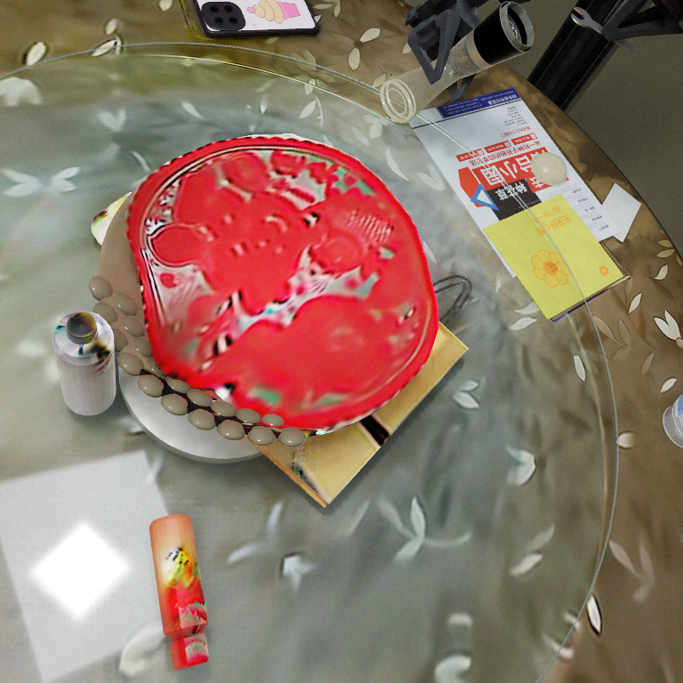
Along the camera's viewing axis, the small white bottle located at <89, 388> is 607 mm out.
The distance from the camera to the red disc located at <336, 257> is 710 mm.
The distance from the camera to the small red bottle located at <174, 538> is 605 mm.
